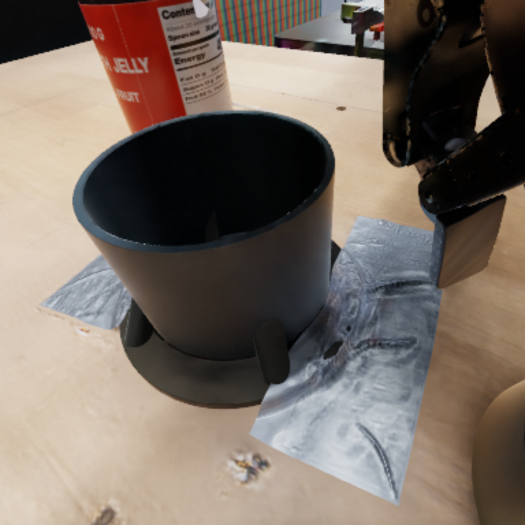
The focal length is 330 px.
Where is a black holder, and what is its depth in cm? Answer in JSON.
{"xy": [229, 193], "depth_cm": 15.7}
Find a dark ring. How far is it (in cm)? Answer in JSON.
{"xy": [510, 494], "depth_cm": 8.1}
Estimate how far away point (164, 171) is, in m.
0.136
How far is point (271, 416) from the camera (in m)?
0.112
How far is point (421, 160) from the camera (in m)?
0.107
